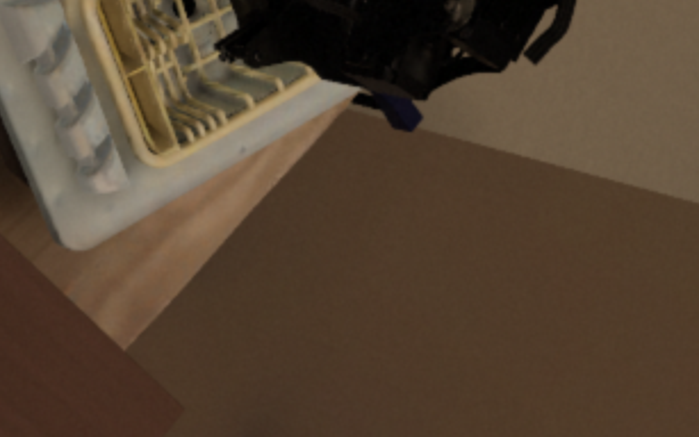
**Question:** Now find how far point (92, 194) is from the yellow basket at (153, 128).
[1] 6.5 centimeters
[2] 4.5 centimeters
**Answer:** [1] 6.5 centimeters

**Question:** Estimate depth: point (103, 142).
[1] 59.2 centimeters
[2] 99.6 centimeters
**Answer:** [1] 59.2 centimeters

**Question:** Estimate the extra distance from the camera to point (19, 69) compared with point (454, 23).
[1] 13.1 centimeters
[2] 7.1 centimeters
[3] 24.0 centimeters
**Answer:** [1] 13.1 centimeters

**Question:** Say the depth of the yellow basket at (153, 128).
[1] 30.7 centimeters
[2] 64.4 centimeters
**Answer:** [2] 64.4 centimeters

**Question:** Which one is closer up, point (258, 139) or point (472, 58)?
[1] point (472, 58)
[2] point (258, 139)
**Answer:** [1] point (472, 58)

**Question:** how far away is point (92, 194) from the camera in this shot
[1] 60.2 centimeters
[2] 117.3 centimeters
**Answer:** [1] 60.2 centimeters

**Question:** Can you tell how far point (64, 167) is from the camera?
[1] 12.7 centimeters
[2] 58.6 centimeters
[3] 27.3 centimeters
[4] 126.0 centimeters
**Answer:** [2] 58.6 centimeters

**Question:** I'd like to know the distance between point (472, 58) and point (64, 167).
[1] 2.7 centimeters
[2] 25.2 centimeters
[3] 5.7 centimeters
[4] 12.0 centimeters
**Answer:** [2] 25.2 centimeters

